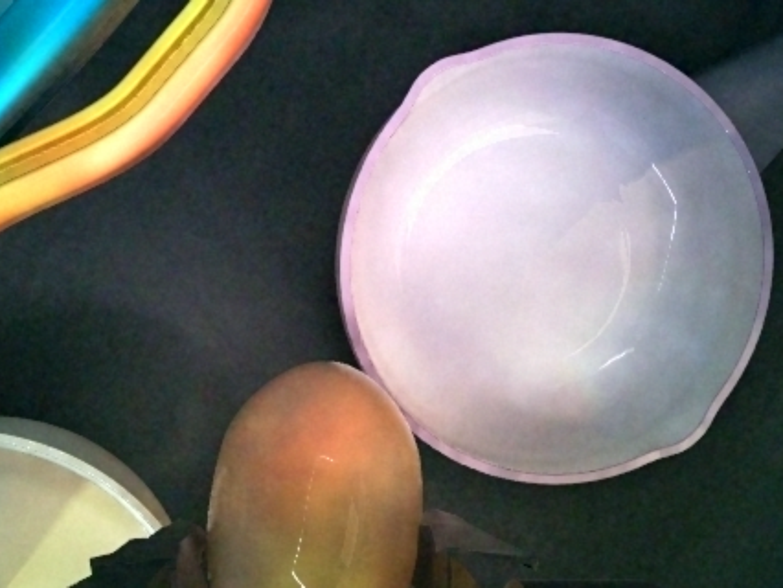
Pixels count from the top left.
Query: Quick check: fingertips to the toy frying pan at column 590, row 340, along the approach axis, how far? Reply in plain English.
Result: About 10.2 cm along the axis.
Query: In the wrist camera image, what side-to-side and up-down translation aligns the tool tip with the toy frying pan at column 590, row 340? Reply in plain English.
Result: Translate 8.0 cm to the right and 1.9 cm up.
